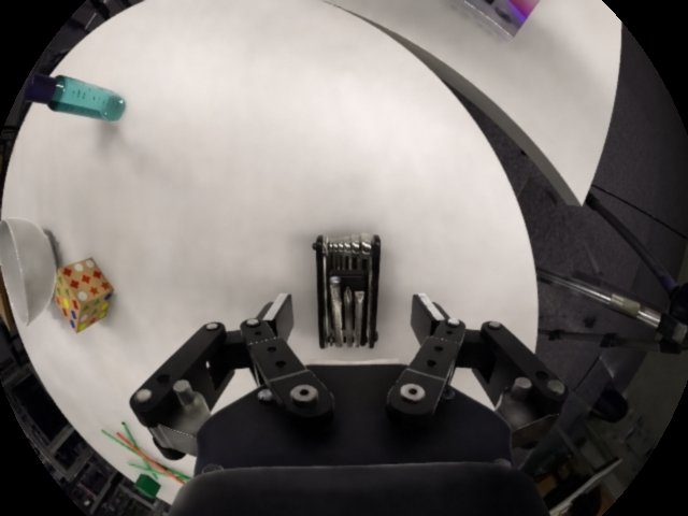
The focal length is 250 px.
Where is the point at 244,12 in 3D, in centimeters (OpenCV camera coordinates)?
(-9.0, -22.1, 13.6)

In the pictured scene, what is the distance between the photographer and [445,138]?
16.6 cm

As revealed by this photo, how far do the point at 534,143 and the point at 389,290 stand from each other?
7.53 inches

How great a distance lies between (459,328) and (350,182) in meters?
0.124

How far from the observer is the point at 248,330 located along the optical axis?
3.77 inches

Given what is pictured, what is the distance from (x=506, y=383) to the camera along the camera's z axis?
0.235ft

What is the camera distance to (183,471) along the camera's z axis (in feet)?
0.949

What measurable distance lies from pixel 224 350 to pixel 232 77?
19.9cm

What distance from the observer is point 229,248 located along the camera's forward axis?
0.614ft

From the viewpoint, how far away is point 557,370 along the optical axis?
1.113 metres

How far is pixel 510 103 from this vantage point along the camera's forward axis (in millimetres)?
158

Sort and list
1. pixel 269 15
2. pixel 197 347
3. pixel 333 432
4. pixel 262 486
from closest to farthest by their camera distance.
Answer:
1. pixel 262 486
2. pixel 333 432
3. pixel 197 347
4. pixel 269 15

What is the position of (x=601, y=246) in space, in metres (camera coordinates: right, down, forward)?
(1.512, -0.066, 0.920)

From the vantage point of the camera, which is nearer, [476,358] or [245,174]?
[476,358]

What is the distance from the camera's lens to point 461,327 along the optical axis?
0.097 meters

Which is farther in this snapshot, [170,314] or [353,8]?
[170,314]

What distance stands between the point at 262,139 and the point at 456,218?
16.0cm
